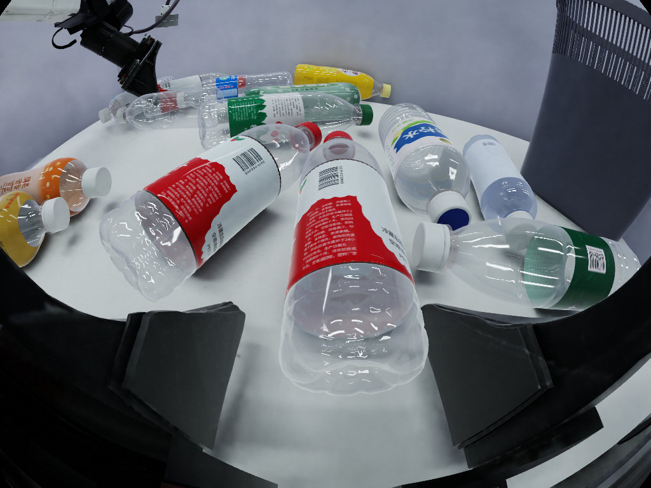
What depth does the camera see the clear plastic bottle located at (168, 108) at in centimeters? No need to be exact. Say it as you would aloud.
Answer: thirty-three centimetres
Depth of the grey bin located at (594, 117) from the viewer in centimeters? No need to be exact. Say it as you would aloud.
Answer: eighteen centimetres
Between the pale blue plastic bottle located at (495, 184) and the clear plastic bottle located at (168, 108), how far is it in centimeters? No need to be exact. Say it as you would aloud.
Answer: forty-three centimetres
